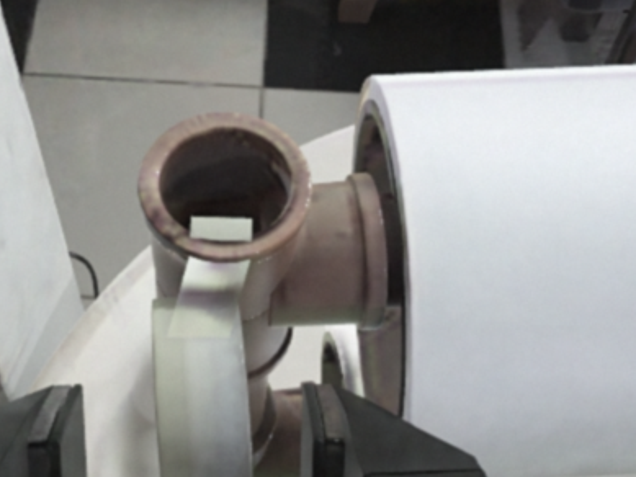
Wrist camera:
The depth at the clear tape roll near (198, 445) is 18 centimetres.
The depth at the point at (530, 417) is 22 centimetres.
The depth at the point at (388, 219) is 21 centimetres.
The depth at the point at (584, 147) is 22 centimetres.
